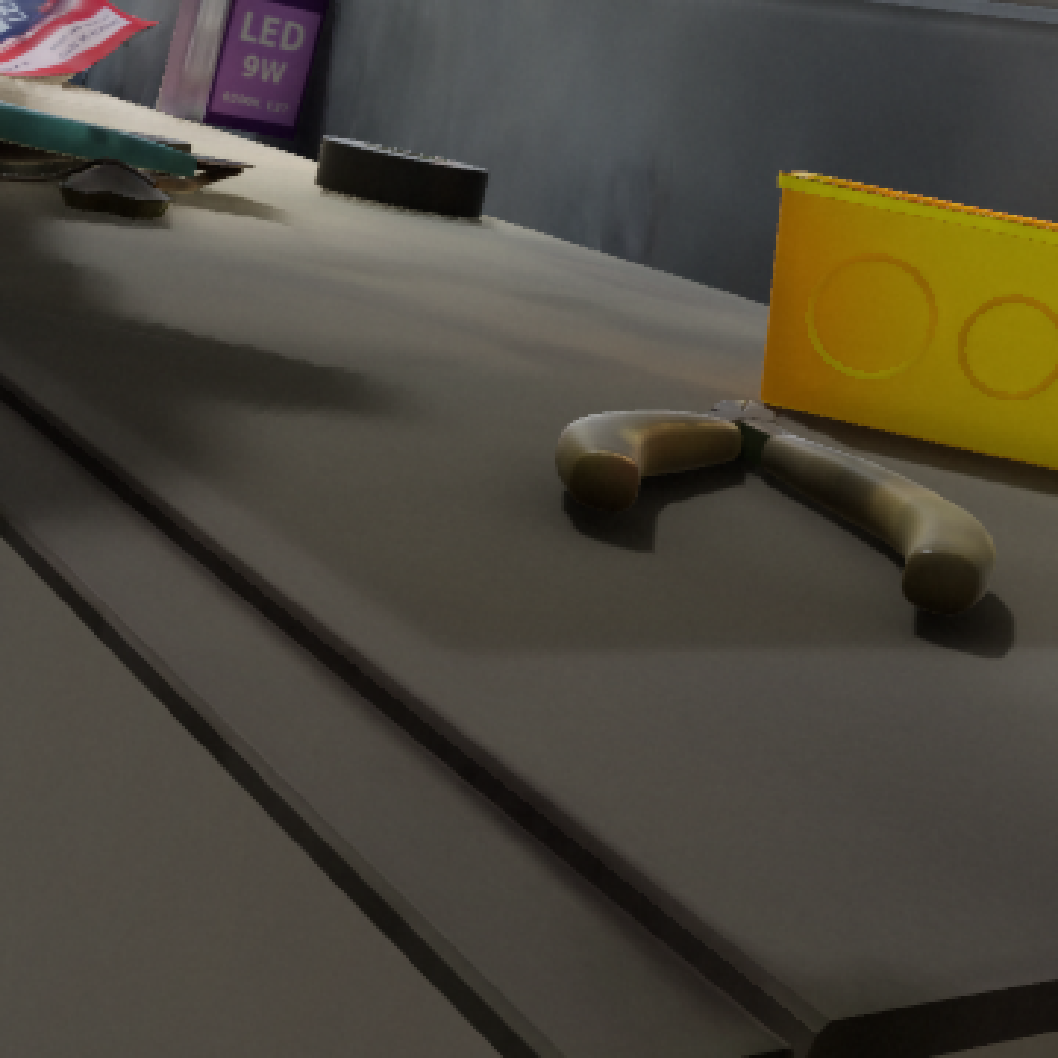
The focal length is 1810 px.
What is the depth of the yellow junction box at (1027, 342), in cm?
36.5
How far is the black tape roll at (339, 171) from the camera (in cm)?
70.0
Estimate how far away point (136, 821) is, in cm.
17.0
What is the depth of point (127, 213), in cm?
47.9
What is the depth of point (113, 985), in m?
0.17
